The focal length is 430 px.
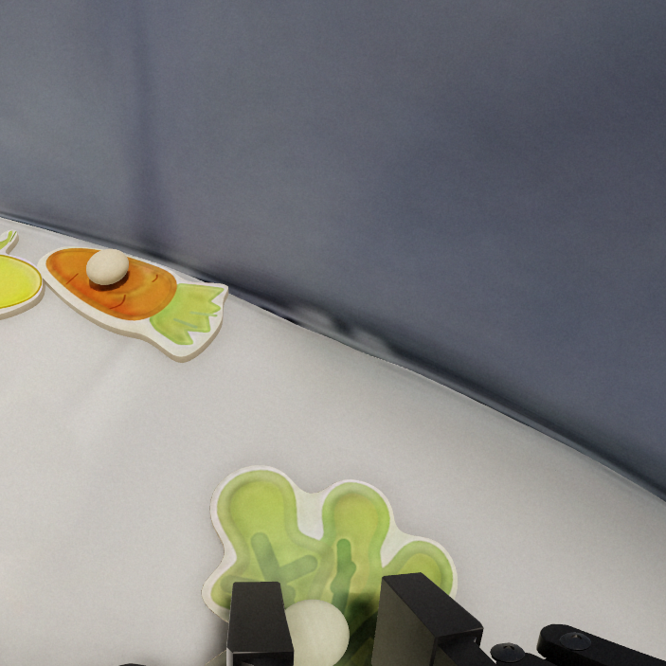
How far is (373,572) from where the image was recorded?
79 mm

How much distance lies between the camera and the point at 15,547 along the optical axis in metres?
0.066

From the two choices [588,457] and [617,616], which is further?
[588,457]

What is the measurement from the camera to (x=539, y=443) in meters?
0.113

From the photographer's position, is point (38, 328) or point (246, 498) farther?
point (38, 328)

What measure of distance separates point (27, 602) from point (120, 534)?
1.05 inches

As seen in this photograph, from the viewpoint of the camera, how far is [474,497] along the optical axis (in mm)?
98

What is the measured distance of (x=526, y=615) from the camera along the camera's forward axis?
0.080 m

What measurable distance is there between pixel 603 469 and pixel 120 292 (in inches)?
6.20

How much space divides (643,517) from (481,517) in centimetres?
6.5

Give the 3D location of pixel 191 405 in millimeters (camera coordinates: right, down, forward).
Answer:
(-34, 17, 100)

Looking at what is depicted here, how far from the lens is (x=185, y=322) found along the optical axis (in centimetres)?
11.4

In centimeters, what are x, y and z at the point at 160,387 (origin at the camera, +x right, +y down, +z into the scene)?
(-4.3, 1.3, 10.2)

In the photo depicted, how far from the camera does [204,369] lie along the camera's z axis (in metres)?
0.108

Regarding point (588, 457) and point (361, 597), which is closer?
point (361, 597)

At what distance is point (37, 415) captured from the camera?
8.9 centimetres

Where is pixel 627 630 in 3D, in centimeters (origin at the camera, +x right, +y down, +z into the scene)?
(8.8, 7.3, 8.0)

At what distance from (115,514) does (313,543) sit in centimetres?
4.4

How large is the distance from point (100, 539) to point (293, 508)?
4.3cm

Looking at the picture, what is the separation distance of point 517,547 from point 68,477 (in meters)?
0.110

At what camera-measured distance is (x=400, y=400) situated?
0.371 feet
